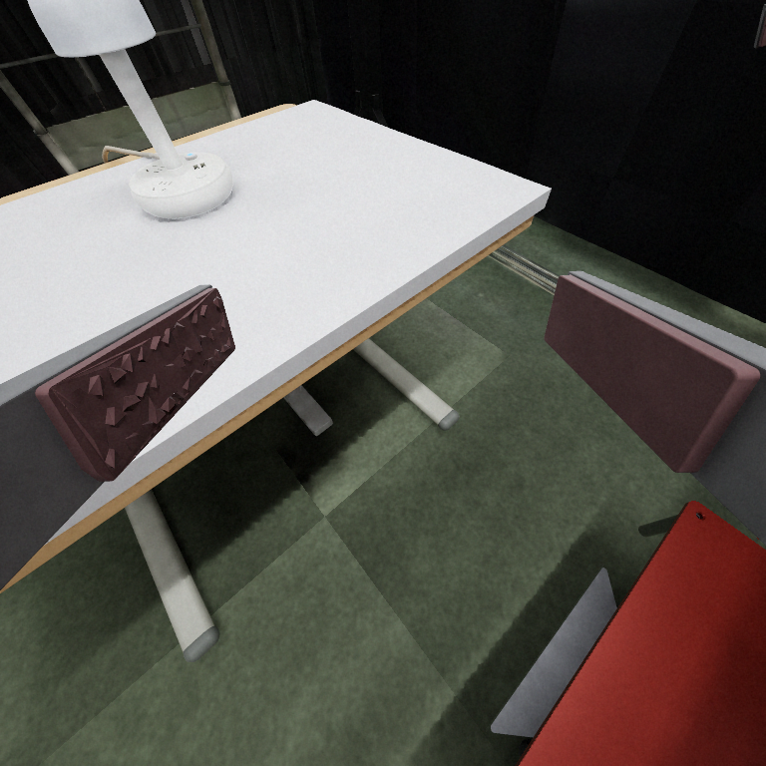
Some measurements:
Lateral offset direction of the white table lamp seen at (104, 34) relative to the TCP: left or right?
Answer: left
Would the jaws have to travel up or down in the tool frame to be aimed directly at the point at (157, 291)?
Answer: down
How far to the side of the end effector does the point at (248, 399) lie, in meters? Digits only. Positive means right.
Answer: -0.111
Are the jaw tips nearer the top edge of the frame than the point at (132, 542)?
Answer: yes
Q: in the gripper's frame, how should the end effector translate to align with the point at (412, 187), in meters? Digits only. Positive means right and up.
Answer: (0.029, 0.029)
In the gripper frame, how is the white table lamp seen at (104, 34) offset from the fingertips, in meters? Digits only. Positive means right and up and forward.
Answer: (-0.242, 0.140, 0.291)
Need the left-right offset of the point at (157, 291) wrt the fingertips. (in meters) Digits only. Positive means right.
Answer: -0.228
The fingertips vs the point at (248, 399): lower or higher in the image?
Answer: higher
